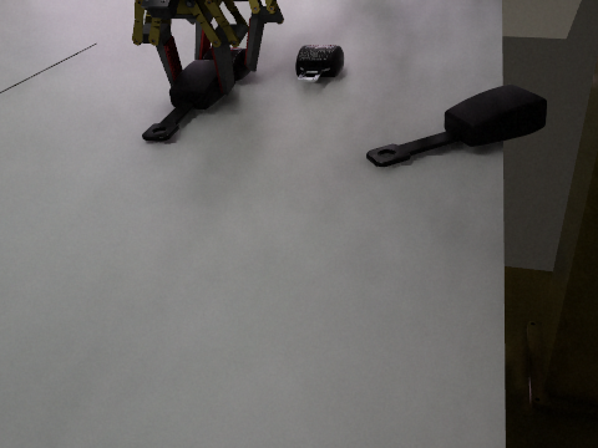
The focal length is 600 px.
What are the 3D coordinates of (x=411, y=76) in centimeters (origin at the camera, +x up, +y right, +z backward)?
(16.8, 12.8, -68.8)

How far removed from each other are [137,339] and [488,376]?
190mm

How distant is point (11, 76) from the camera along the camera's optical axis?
0.779 metres

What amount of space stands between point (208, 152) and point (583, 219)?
45.0 cm

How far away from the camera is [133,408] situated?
296mm

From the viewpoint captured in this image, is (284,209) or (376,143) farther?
(376,143)

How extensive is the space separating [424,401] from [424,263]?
114 mm

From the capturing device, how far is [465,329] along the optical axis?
13.04 inches

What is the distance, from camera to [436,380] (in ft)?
0.988

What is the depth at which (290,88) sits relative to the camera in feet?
2.224

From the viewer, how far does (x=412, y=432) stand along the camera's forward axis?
0.275 metres

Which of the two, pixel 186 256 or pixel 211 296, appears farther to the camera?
pixel 186 256

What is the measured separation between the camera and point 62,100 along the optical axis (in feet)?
2.275

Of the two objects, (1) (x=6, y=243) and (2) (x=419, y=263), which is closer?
(2) (x=419, y=263)

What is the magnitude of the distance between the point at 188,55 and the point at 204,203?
41.8 cm

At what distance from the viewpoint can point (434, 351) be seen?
31.8 cm

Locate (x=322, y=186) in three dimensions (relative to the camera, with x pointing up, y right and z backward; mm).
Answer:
(30, 18, -480)
